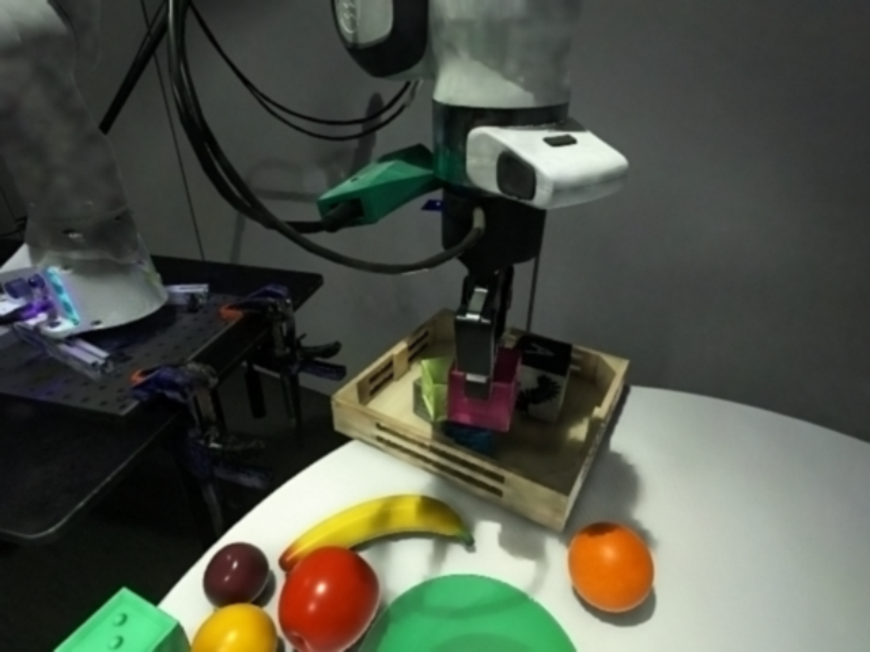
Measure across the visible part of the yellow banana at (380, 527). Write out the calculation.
Physical span ≈ 15.8 cm
Edges: (295, 540), (459, 516)
Span in pixels = √((459 − 295)² + (540 − 516)²) = 166 px
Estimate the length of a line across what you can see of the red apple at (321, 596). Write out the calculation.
Physical span ≈ 7.3 cm
Edges: (293, 568), (360, 635)
Span in pixels = √((360 − 293)² + (635 − 568)²) = 95 px
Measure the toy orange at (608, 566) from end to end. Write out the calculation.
Physical span ≈ 7.0 cm
Edges: (568, 566), (653, 566)
Span in pixels = 653 − 568 = 85 px
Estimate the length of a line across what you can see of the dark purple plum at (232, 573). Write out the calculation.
Physical span ≈ 5.1 cm
Edges: (214, 555), (256, 597)
Span in pixels = √((256 − 214)² + (597 − 555)²) = 59 px
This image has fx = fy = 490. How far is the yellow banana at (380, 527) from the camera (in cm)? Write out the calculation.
Distance from the camera = focal length × physical span / span in pixels = 490 × 15.8 / 166 = 46.6 cm
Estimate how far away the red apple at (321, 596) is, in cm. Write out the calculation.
Distance from the camera = focal length × physical span / span in pixels = 490 × 7.3 / 95 = 37.7 cm
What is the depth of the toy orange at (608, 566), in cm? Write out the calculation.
Distance from the camera = focal length × physical span / span in pixels = 490 × 7.0 / 85 = 40.4 cm
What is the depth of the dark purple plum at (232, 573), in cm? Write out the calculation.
Distance from the camera = focal length × physical span / span in pixels = 490 × 5.1 / 59 = 42.4 cm
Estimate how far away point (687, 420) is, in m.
0.665
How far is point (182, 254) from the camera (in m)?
1.880
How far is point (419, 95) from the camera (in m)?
1.203
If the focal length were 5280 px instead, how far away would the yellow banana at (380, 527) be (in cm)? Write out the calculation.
Distance from the camera = focal length × physical span / span in pixels = 5280 × 15.8 / 166 = 502.6 cm
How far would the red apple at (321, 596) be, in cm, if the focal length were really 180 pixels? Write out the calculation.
Distance from the camera = focal length × physical span / span in pixels = 180 × 7.3 / 95 = 13.8 cm
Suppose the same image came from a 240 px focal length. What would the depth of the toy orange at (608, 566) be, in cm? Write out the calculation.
Distance from the camera = focal length × physical span / span in pixels = 240 × 7.0 / 85 = 19.8 cm
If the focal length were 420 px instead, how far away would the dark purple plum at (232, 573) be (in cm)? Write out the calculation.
Distance from the camera = focal length × physical span / span in pixels = 420 × 5.1 / 59 = 36.3 cm
